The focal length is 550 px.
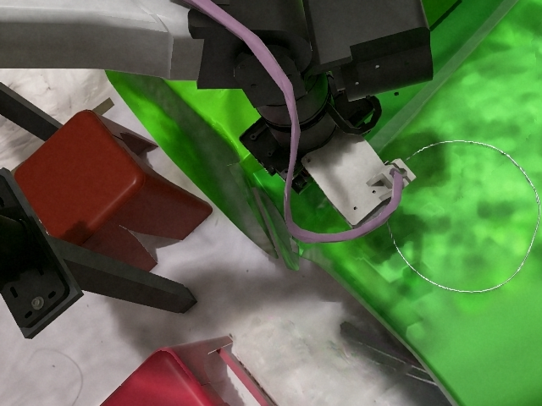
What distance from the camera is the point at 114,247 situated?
40.84 inches

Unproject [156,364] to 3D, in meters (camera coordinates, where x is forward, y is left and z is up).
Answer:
(0.854, 0.177, -0.249)

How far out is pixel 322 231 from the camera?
0.61 meters

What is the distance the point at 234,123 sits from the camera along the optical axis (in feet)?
2.16

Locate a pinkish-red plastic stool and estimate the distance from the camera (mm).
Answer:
[178,362], 853 mm

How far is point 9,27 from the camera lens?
271 mm

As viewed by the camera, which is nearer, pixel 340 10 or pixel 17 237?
pixel 340 10

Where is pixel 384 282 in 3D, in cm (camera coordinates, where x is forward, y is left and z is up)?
(54.8, -11.3, -7.8)

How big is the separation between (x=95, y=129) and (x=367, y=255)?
646mm

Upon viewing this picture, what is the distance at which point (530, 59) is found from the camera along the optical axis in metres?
0.57

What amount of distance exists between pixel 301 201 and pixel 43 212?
1.780 ft

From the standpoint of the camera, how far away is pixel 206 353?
948mm

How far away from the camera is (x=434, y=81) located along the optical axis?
691mm

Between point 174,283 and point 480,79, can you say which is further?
point 174,283

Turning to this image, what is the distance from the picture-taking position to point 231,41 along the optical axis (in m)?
0.29

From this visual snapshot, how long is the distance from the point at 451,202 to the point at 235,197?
0.35 metres

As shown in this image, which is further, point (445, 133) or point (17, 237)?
point (17, 237)

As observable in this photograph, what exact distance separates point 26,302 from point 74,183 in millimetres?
399
